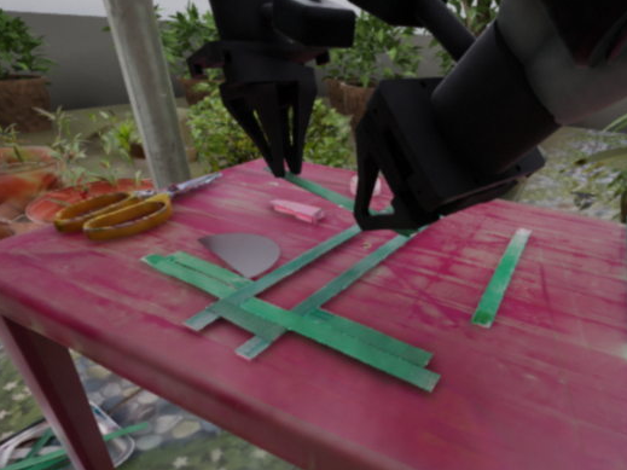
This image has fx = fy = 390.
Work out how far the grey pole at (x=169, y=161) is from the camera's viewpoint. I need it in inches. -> 40.8
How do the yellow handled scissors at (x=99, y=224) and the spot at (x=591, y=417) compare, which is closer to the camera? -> spot at (x=591, y=417)
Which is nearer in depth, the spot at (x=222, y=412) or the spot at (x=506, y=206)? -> spot at (x=222, y=412)
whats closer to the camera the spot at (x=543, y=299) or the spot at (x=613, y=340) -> spot at (x=613, y=340)
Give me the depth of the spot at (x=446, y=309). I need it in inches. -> 11.3
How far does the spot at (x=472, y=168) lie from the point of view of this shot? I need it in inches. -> 7.6
